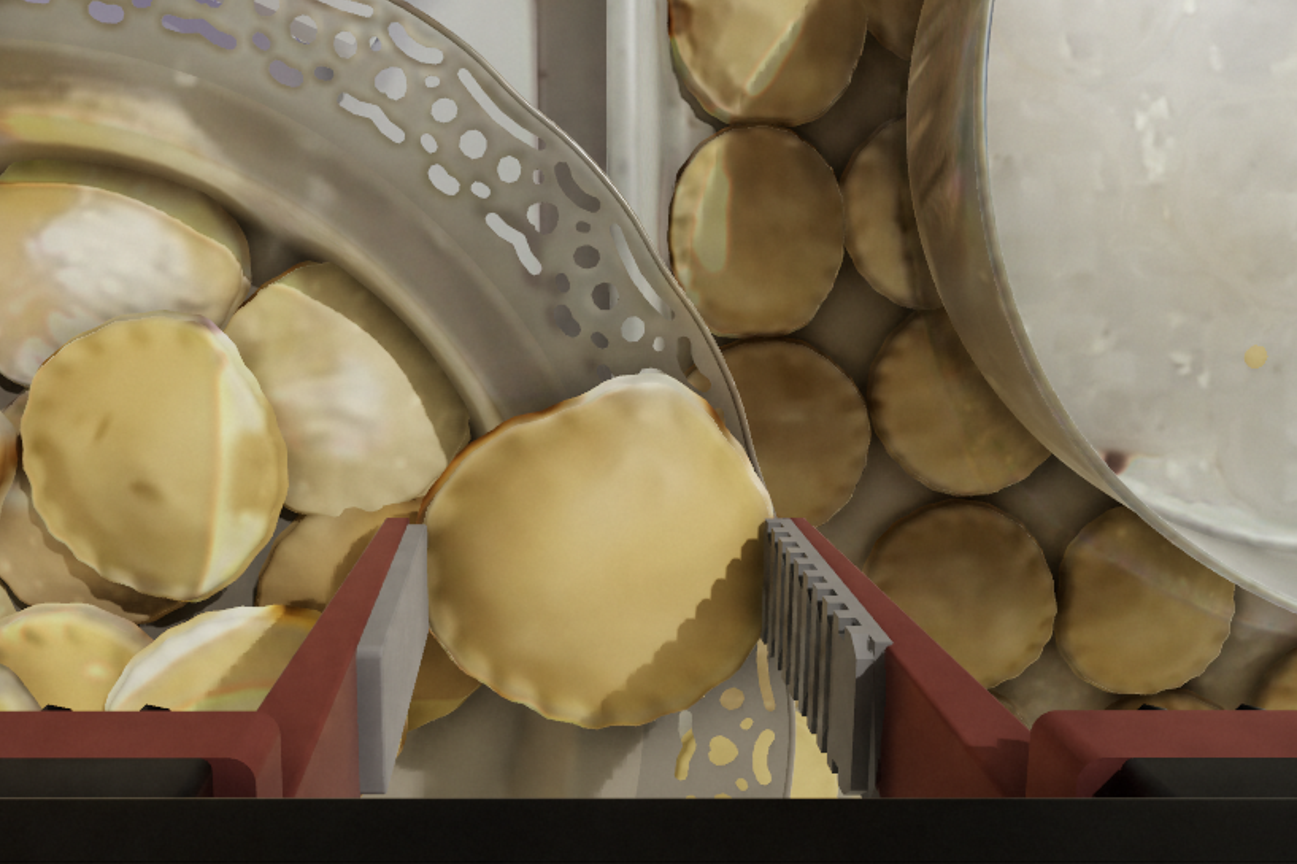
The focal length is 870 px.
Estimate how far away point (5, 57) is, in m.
0.152
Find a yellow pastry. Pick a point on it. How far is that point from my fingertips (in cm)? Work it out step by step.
Where the fingertips would meet: at (595, 577), depth ≈ 13.9 cm
Yellow pastry: at (599, 534), depth ≈ 13.1 cm
Ahead = object depth − fingertip depth = 13.1 − 13.9 = -0.8 cm
Right of the fingertips ≈ 0.0 cm
Down from the fingertips ≈ -0.9 cm
Straight-line distance = √(ahead² + right² + down²) = √((-0.8)² + 0.0² + (-0.9)²) = 1.2 cm
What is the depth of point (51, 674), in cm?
16.7
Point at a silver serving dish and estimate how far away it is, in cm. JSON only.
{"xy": [7, 84], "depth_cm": 15.2}
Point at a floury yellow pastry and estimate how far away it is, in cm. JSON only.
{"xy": [145, 246], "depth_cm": 16.6}
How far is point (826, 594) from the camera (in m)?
0.112
